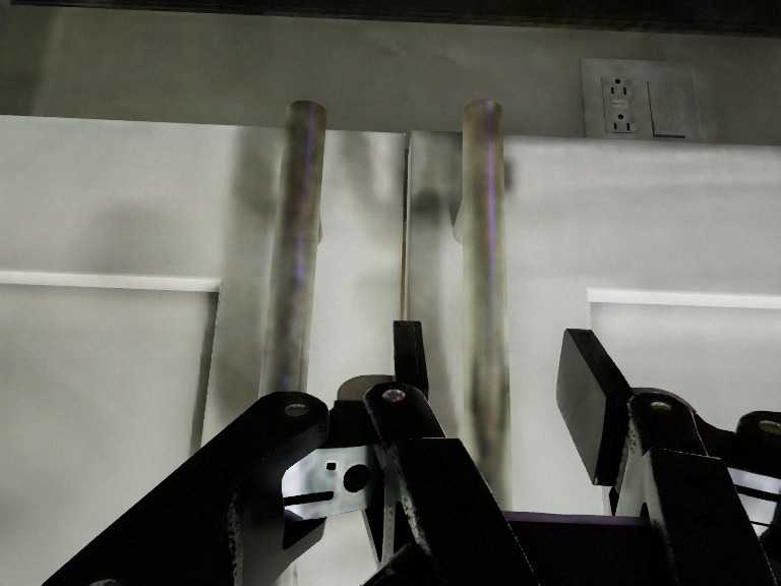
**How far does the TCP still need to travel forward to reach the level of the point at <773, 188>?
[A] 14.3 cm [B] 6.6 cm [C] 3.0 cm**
B

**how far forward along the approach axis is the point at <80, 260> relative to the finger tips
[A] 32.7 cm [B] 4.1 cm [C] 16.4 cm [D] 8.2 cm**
B

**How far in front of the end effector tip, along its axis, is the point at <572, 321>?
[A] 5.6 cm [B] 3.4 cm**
B

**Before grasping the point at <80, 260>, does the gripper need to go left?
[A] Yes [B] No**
A

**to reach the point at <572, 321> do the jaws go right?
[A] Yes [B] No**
A

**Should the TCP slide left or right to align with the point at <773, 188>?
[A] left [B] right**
B

